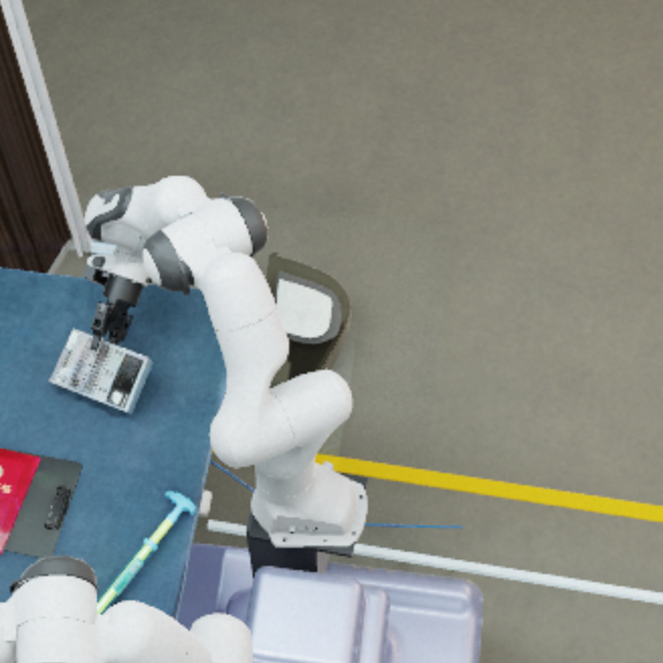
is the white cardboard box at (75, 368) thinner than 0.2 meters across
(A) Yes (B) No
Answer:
(A)
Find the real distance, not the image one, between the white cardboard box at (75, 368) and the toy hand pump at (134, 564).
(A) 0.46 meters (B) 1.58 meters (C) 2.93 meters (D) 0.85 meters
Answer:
(A)
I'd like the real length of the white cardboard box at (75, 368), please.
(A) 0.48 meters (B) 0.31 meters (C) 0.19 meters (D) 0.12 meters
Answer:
(C)
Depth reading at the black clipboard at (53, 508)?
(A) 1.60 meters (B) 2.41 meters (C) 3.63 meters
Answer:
(B)
